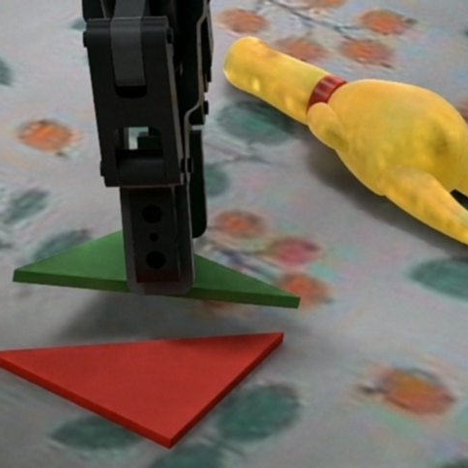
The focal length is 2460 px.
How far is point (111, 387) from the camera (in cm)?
80.1
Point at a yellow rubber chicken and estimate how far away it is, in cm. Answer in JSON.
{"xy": [408, 141], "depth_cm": 89.9}
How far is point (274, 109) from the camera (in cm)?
95.8
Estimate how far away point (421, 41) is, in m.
1.013
